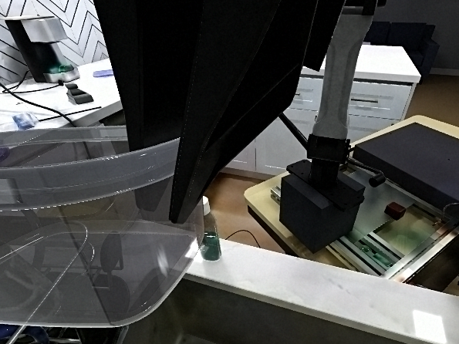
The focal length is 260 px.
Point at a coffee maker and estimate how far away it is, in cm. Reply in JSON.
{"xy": [37, 34], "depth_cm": 111.2}
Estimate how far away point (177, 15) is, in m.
0.079
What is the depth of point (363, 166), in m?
0.868
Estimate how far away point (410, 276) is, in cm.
57.4
